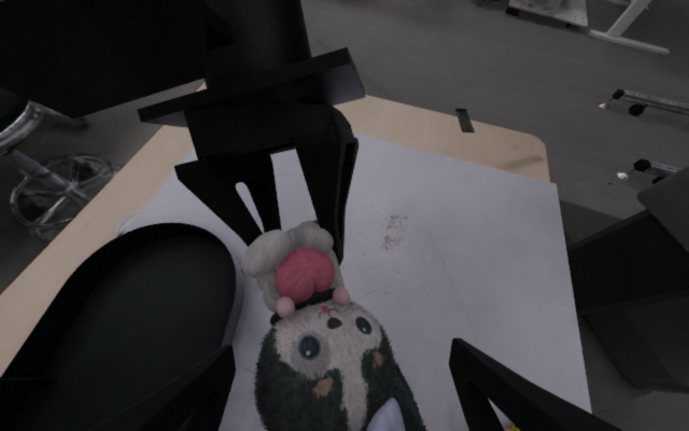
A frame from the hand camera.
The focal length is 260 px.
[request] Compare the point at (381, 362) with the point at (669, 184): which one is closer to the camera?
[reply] the point at (381, 362)
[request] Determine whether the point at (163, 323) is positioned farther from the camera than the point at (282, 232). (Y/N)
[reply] Y
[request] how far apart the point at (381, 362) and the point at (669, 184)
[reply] 47.4 cm
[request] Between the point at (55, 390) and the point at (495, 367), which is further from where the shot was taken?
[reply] the point at (55, 390)
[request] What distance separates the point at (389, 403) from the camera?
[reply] 10.7 cm
